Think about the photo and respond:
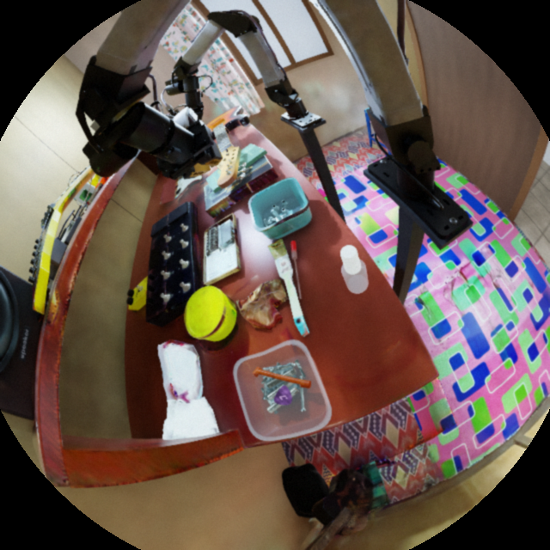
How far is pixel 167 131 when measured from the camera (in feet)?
0.655

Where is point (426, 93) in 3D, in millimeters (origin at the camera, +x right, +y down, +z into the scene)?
(1051, -1260, 789)

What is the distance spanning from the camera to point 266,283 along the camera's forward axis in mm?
341

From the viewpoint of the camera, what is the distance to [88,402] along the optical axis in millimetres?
297

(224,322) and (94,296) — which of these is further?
(94,296)

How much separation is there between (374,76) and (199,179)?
2.175 ft

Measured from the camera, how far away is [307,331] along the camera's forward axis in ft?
0.906

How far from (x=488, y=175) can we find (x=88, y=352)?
6.938ft

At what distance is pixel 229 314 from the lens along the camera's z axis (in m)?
0.330

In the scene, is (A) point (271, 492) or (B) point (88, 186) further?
(A) point (271, 492)

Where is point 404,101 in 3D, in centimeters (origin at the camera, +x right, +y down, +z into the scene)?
(13.5, -18.1, 13.7)

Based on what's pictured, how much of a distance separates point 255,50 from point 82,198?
0.645 meters

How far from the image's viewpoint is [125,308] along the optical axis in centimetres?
57.1

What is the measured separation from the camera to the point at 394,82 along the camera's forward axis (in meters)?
0.124

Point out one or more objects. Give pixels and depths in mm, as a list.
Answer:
- white tissue paper (180, 426): 243 mm
- tissue pack (175, 365): 314 mm
- teal parts box (293, 223): 349 mm
- clear plastic container (253, 403): 248 mm

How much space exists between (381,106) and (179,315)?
48.8 centimetres

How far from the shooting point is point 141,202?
0.897 m
